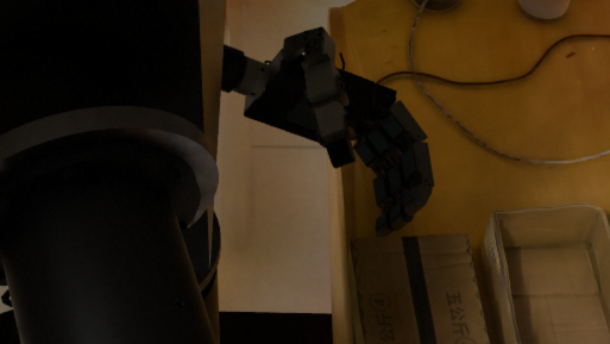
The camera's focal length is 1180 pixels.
[request] Could you work out the distance between the surface at x=572, y=263 and the brown open cardboard box at x=567, y=320? Tell me briefly.
[reply] Approximately 0.08 m.
[request] The surface at x=338, y=74 — depth? Tell me briefly.
[reply] Around 1.29 m.
[request] The surface at x=356, y=117 to the surface at x=608, y=262, how far? Tell me briefly.
[reply] They're about 0.33 m apart.
